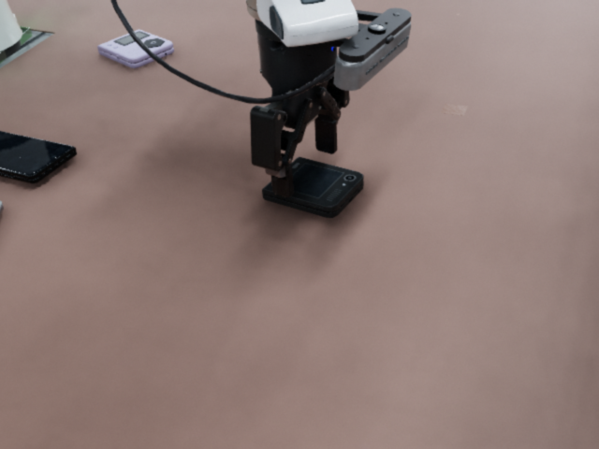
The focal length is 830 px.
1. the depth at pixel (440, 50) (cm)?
114 centimetres
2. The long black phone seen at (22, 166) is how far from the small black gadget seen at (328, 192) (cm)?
35 centimetres
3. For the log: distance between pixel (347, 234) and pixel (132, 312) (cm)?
22 centimetres
